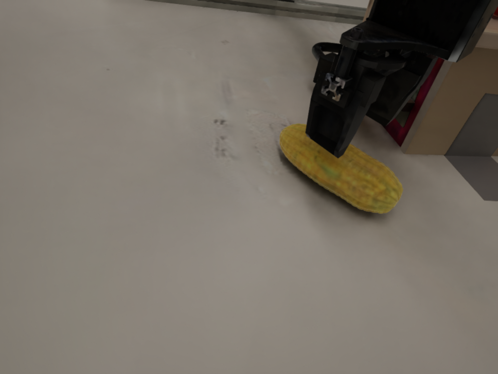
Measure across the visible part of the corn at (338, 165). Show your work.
Actual size ~ 9.0 cm
Edges: (281, 130), (397, 202)
Size in the image = sqrt((397 - 281)**2 + (202 - 130)**2) = 137 px
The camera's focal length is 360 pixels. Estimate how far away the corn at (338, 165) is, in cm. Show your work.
Distance = focal length * actual size / size in the image = 360 * 9.0 / 137 = 23.6 cm
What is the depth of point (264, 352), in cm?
16.3
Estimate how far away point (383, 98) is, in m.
0.234
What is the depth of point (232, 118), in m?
0.303
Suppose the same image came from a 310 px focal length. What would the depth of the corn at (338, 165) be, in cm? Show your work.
Distance = focal length * actual size / size in the image = 310 * 9.0 / 137 = 20.4 cm
